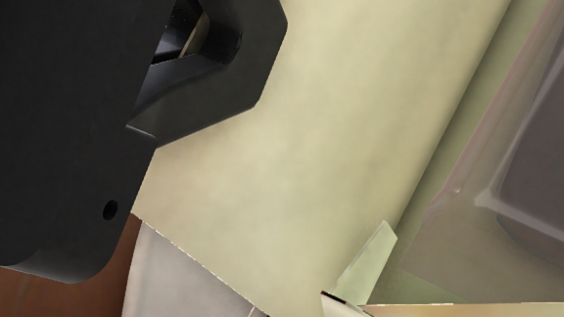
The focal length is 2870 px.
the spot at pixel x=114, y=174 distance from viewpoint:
32 centimetres
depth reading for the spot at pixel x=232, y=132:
42 centimetres
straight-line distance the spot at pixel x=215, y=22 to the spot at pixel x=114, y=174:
9 centimetres
